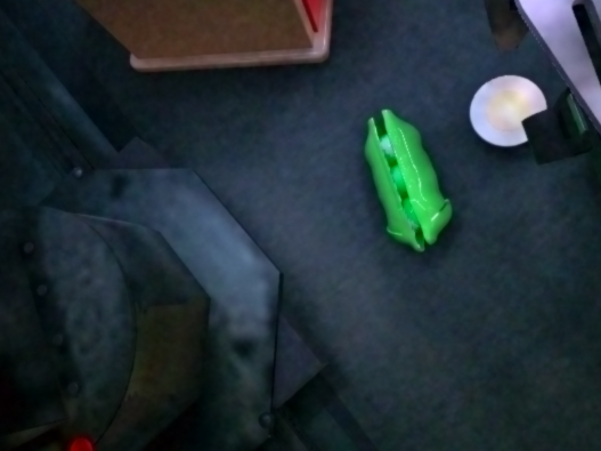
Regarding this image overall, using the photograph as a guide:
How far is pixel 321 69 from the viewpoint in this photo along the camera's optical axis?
0.341 metres

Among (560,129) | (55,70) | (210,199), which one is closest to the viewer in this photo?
(560,129)

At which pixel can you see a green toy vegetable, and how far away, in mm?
[387,170], 290 mm

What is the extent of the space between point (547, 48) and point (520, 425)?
200mm

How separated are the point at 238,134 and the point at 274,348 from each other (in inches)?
6.01

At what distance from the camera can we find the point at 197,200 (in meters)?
0.294

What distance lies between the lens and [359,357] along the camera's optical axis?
0.979ft

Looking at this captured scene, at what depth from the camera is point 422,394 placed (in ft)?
0.941

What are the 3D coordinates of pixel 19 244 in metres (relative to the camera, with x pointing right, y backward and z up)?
(-0.132, -0.230, -0.009)

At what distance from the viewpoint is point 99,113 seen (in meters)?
0.379

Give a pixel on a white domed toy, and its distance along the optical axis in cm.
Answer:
[503,127], 28.5 cm

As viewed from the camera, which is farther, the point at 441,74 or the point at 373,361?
the point at 441,74

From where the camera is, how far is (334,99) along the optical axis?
1.096ft

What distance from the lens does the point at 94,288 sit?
0.710 feet

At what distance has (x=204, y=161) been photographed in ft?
1.139

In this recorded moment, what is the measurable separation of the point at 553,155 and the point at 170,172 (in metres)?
0.205

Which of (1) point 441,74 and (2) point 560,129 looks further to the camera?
(1) point 441,74

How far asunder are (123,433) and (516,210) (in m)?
0.236

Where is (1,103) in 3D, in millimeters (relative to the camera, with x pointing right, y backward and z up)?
(-249, -405, 101)
